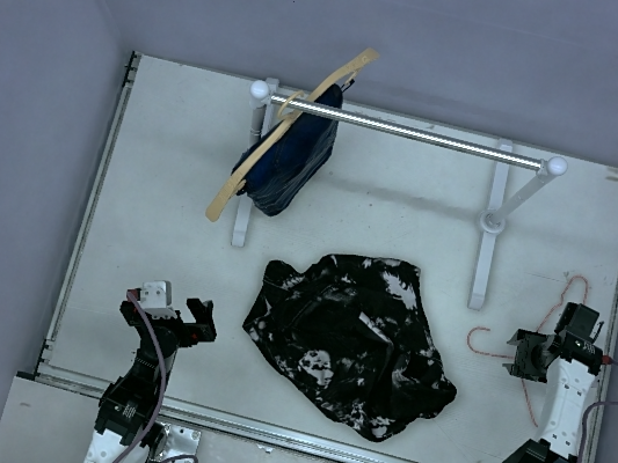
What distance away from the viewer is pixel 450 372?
64.20 inches

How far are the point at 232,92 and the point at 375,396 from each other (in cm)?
72.5

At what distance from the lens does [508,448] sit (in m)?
1.605

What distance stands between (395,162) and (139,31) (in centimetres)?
61.3

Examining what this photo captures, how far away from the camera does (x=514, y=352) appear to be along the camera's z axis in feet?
5.382

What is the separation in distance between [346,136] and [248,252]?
1.095 ft

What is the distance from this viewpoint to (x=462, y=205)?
1.695m

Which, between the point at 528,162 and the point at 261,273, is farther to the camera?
the point at 261,273

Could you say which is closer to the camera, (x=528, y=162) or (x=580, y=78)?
(x=528, y=162)

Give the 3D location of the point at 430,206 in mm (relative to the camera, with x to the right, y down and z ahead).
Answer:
(261, -54, 1693)

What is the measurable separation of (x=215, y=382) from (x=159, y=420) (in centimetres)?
13.5

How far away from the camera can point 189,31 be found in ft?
5.269

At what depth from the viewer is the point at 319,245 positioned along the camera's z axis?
1673 mm

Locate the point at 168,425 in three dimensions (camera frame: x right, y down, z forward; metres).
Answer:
(-0.283, 0.392, 1.575)

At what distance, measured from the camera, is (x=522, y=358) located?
1490 millimetres

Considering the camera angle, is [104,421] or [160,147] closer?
[104,421]

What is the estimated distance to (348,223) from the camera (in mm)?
1683
